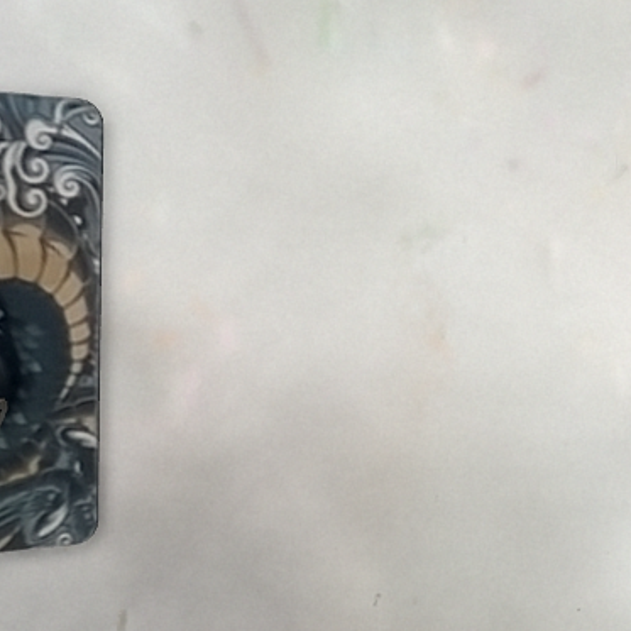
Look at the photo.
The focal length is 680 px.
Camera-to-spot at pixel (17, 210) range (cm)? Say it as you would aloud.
Twenty-six centimetres.
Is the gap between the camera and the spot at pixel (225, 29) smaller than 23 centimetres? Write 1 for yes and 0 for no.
0
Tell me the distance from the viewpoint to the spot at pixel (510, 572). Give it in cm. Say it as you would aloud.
Thirty-eight centimetres.
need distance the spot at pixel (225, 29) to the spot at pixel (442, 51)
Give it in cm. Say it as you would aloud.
Eleven centimetres.
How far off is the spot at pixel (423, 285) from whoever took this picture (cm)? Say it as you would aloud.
Thirty-five centimetres.
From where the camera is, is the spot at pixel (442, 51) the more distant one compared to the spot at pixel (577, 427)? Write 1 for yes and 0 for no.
0
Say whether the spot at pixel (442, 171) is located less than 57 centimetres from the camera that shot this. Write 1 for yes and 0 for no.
1
